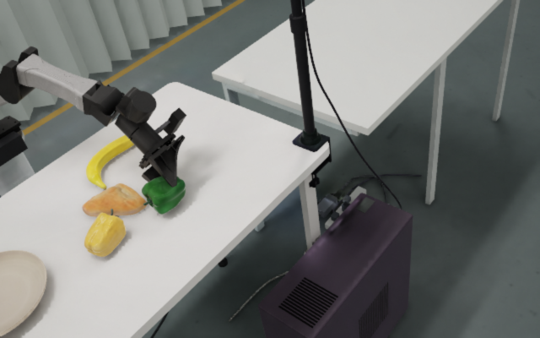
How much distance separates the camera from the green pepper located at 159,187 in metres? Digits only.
1.23
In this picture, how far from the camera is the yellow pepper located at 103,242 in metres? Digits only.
1.16
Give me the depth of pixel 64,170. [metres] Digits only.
1.43
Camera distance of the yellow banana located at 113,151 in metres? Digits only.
1.42
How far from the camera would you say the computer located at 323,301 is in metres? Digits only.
1.41
